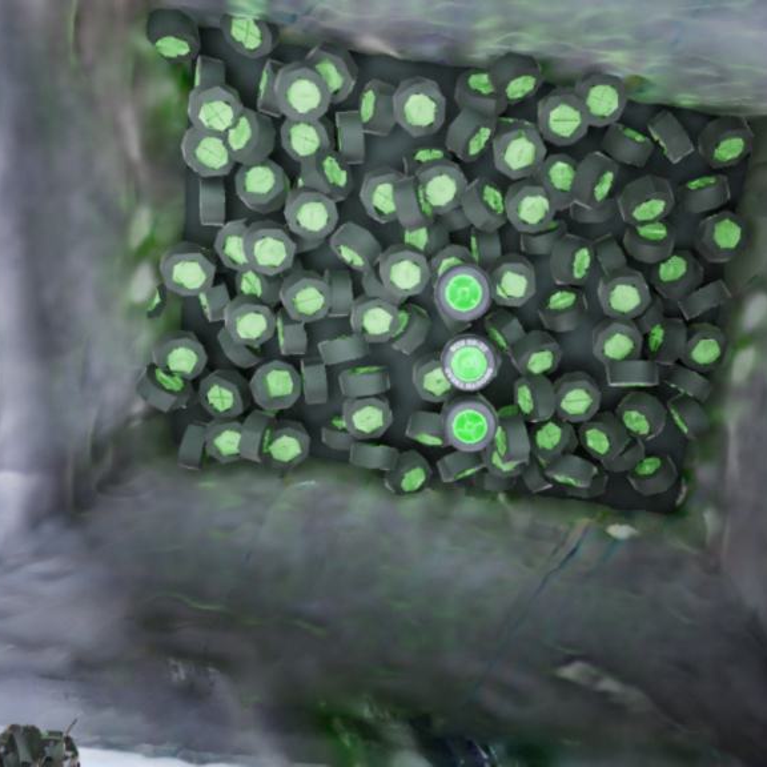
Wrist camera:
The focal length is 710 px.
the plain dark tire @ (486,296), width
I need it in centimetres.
5.0 centimetres

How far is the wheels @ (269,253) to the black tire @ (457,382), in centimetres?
21.2 centimetres

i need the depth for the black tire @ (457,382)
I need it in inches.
25.1 inches

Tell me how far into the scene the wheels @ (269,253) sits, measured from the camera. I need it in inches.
26.0 inches

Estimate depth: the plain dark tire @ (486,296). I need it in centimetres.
62.3 centimetres

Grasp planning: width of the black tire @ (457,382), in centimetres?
4.9 centimetres

